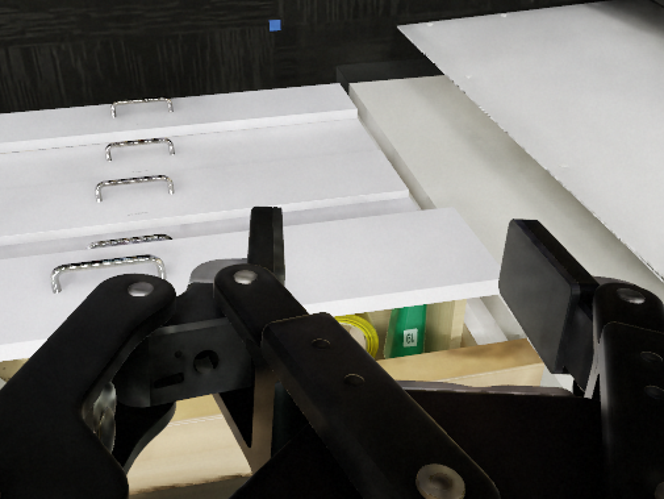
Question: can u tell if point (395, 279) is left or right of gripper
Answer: Right.

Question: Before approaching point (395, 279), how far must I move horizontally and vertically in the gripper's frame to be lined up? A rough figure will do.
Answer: 8 cm to the right, 21 cm down.

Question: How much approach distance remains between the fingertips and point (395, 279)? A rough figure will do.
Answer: Around 38 cm.

